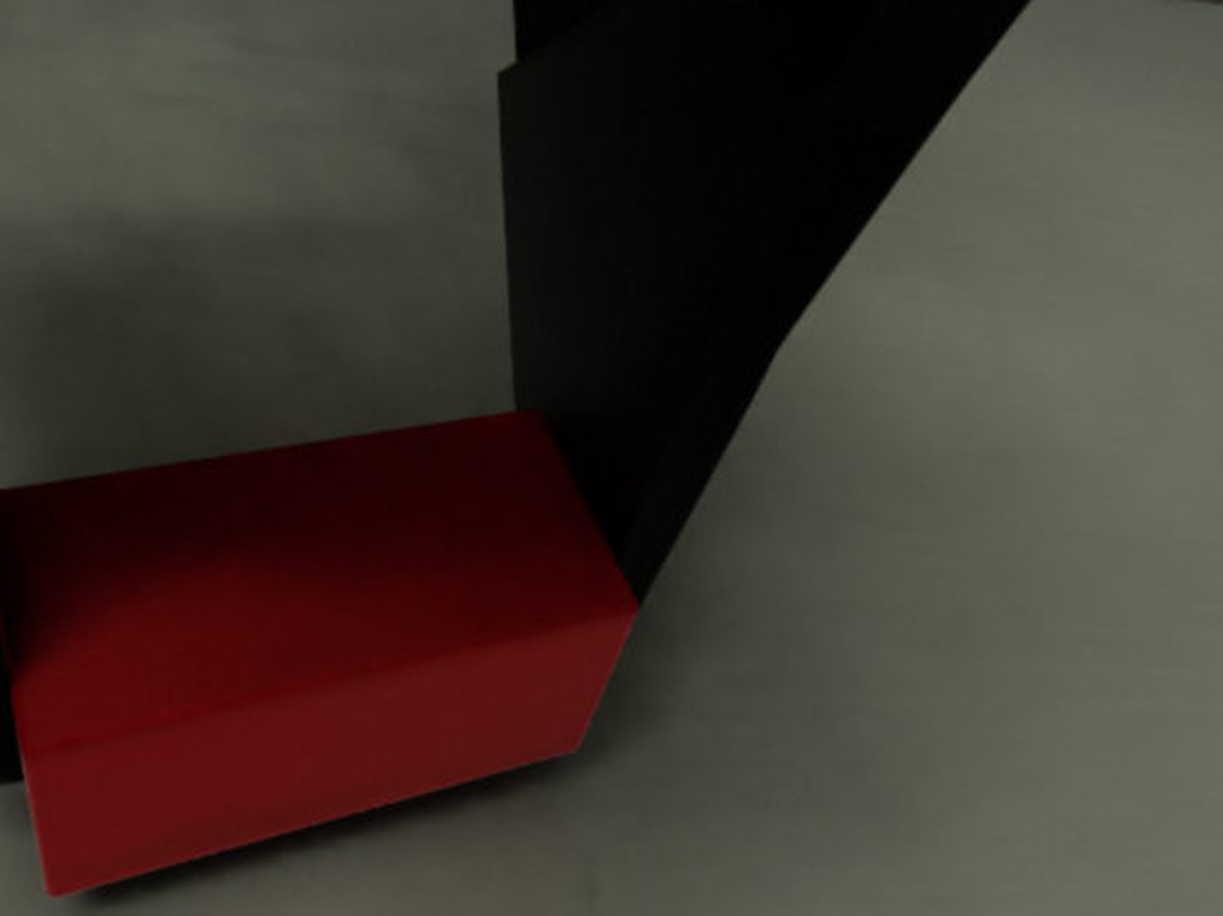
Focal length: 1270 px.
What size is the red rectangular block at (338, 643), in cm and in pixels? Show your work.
Physical span ≈ 4.9 cm
Edge pixels: (11, 696), (634, 597)
Span in the image = sqrt((634 - 11)^2 + (696 - 597)^2) = 631 px
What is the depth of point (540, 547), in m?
0.11
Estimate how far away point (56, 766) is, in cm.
9.2
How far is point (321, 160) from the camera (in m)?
0.20
